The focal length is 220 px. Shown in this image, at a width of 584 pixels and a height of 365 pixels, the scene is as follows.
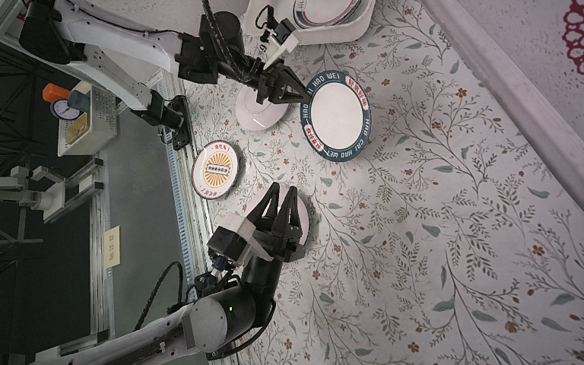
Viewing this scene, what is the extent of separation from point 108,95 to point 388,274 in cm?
125.6

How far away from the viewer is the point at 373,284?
0.438 metres

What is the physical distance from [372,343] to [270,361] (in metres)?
0.235

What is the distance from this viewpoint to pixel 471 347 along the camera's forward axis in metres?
0.362

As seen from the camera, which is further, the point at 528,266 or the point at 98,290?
the point at 98,290

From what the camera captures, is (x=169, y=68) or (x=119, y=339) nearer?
(x=119, y=339)

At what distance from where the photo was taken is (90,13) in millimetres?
368

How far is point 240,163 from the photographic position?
63.4 cm

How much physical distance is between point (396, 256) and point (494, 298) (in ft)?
0.497

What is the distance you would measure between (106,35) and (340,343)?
0.712 meters

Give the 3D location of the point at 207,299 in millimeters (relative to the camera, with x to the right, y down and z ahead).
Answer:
(-100, 138, 261)

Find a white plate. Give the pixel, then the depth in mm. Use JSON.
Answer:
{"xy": [334, 137], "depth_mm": 471}

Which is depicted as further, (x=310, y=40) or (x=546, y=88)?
(x=310, y=40)

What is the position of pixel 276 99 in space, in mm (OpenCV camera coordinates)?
(-33, -177, 477)

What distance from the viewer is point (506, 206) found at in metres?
0.376

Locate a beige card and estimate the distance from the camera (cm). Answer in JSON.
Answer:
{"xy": [109, 242], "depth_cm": 81.8}

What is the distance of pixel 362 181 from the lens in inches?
19.01

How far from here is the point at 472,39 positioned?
0.453m

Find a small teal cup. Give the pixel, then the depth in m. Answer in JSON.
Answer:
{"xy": [79, 99], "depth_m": 0.869}

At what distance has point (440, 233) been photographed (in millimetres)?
407
